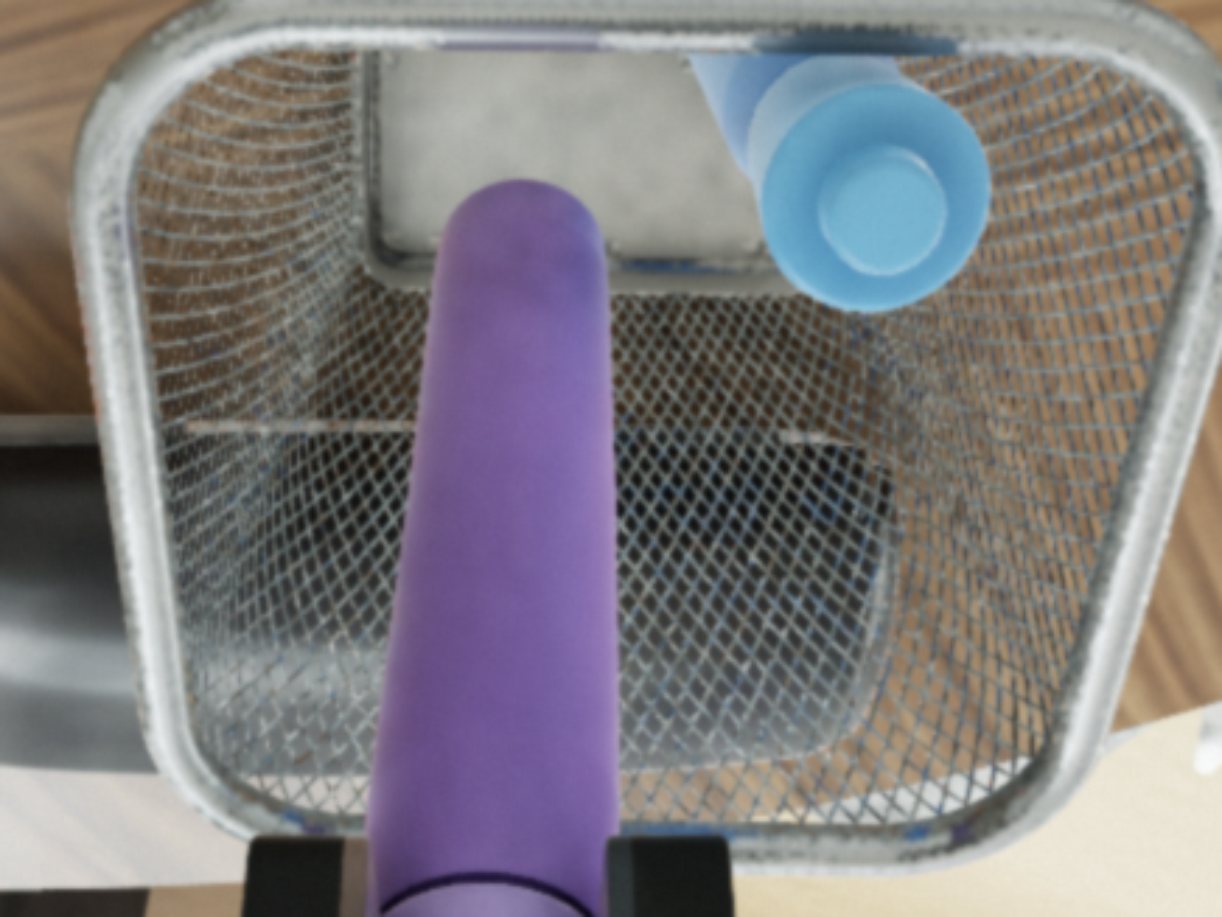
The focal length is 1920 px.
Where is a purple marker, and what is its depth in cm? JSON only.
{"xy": [486, 792], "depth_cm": 11.8}
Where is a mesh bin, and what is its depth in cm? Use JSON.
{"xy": [553, 32], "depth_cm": 15.1}
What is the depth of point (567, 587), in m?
0.136
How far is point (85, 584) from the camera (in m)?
0.278
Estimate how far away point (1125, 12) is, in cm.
15.1
